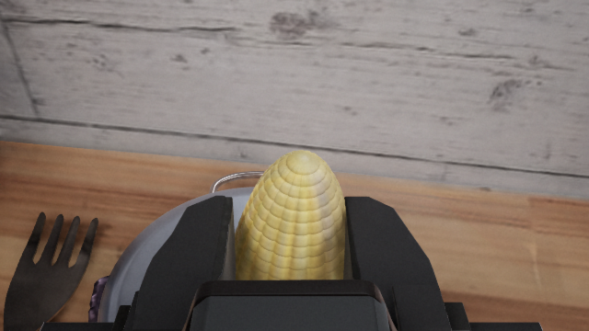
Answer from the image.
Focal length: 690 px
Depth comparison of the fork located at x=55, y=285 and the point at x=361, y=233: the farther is the fork located at x=55, y=285.
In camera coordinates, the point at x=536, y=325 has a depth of 0.138 m.
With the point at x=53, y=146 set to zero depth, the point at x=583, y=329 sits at -0.056 m.
